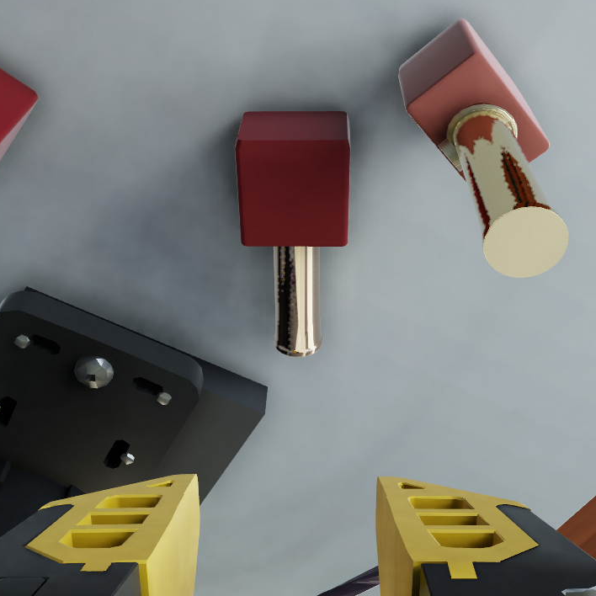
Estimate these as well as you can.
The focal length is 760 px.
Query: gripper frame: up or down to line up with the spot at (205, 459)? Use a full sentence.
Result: For pointing at the spot at (205, 459), the required vertical shift in the gripper's frame is down.
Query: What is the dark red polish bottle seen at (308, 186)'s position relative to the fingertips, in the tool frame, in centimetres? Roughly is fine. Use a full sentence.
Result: The hand-frame displacement from the fingertips to the dark red polish bottle seen at (308, 186) is 1 centimetre to the right, 6 centimetres up and 5 centimetres forward.
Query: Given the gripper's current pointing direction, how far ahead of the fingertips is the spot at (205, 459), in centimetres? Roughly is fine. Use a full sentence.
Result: The axial distance from the jaws to the spot at (205, 459) is 10 centimetres.
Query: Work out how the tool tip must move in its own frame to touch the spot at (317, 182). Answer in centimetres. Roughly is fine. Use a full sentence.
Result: In the end effector's own frame, reaching the spot at (317, 182) takes a move of 1 centimetre to the right, 6 centimetres up and 5 centimetres forward.
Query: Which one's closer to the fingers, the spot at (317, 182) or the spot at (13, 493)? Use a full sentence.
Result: Between the spot at (317, 182) and the spot at (13, 493), the closer to the fingers is the spot at (317, 182).
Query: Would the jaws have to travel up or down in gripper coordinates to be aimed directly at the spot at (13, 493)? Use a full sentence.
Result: In the tool frame, pointing straight at the spot at (13, 493) requires the gripper to move down.
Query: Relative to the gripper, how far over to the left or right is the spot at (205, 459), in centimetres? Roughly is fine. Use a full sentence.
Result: In the left-right direction, the spot at (205, 459) is displaced from the claw by 3 centimetres to the left.
